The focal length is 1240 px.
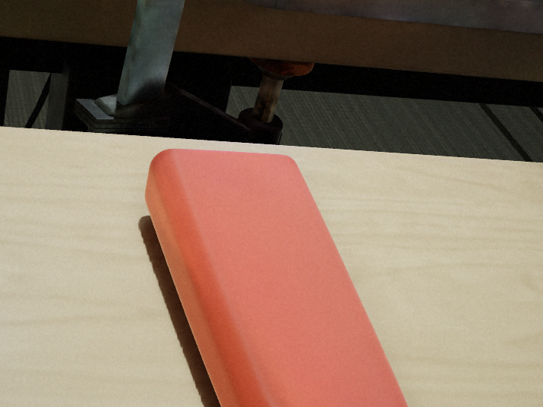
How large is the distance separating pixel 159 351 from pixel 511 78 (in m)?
0.30

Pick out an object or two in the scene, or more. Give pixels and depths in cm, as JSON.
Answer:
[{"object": "red sleeve", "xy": [221, 245], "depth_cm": 29.6}]

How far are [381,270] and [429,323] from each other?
0.02 metres

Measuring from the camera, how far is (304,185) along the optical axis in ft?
1.08

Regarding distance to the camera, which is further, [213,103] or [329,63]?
[213,103]

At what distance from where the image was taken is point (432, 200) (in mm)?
381

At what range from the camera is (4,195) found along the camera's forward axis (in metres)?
0.33

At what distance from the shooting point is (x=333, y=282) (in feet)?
0.96

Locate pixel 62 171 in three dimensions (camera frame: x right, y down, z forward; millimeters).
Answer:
(-59, -9, 349)

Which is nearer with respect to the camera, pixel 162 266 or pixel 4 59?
pixel 162 266

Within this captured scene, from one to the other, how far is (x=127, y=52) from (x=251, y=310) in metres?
0.22

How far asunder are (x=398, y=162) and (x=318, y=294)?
0.12 metres

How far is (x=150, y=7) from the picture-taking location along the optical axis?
46.4 centimetres

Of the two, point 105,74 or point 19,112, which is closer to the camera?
point 105,74

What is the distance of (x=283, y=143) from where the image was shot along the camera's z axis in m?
2.11

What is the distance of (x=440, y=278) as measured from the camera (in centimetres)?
34.2

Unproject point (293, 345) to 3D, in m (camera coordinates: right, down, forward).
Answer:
(0.005, 0.031, 0.270)

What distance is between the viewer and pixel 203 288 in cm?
28.5
